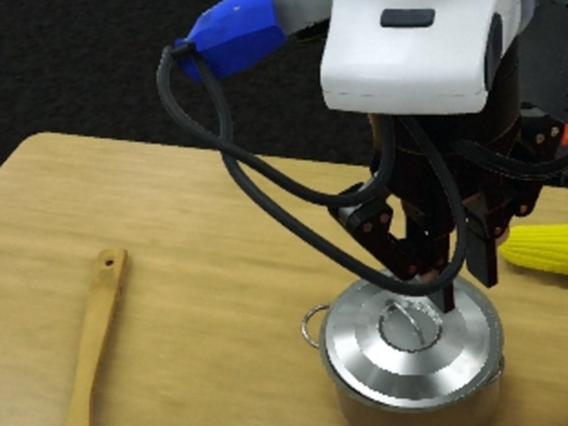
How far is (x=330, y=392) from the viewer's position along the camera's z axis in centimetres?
63.6

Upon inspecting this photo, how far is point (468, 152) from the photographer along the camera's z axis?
1.324 ft

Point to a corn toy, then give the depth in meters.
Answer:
[547, 250], 0.662 meters

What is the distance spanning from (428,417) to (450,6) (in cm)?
30.1

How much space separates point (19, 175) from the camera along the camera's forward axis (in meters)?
0.878

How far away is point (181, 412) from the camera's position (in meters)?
0.645

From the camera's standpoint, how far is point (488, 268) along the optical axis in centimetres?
50.3

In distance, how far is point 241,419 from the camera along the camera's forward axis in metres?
0.632

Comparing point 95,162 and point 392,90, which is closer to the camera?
point 392,90

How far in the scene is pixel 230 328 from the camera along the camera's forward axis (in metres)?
0.694

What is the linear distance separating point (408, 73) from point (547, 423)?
0.348 metres

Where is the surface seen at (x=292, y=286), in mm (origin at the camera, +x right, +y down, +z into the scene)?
(7, 59, 715)

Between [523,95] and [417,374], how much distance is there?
521 mm

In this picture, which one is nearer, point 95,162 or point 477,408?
point 477,408

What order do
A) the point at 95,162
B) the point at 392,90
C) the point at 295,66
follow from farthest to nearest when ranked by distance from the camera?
the point at 295,66 > the point at 95,162 > the point at 392,90

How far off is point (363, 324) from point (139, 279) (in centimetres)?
23.4

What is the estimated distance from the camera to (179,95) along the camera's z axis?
2.337 meters

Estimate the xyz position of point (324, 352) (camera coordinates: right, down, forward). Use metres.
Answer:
(0.027, 0.092, 0.590)

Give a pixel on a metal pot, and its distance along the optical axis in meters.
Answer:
(363, 410), 0.573 meters
